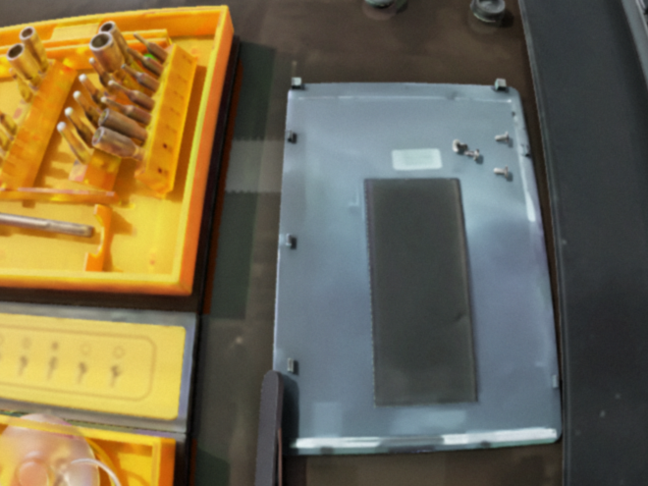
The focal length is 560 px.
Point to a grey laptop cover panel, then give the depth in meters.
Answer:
[460,360], 0.154 meters

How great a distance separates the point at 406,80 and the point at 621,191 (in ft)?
0.275

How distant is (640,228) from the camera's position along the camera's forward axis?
0.165 meters

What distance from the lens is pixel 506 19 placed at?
202mm

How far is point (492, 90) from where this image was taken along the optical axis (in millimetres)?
187

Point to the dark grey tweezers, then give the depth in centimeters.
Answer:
(270, 453), 14.2 centimeters

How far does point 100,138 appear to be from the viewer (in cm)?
14.9

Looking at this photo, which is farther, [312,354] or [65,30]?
[65,30]

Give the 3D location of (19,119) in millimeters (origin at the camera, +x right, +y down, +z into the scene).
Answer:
(-104, -44, 171)

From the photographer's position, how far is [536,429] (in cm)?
14.7

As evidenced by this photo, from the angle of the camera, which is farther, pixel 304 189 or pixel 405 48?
pixel 405 48

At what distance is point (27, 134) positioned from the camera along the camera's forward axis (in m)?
0.171

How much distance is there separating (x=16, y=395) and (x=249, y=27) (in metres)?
0.153

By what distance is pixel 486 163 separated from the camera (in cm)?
17.7

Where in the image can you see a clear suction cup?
[37, 476]

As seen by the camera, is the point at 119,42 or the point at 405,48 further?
the point at 405,48

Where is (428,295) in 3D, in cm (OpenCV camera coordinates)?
(3.1, 1.5, 16.2)

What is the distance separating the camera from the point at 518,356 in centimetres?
15.5

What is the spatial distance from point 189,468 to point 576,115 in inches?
6.76

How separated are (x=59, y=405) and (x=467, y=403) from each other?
0.121 metres
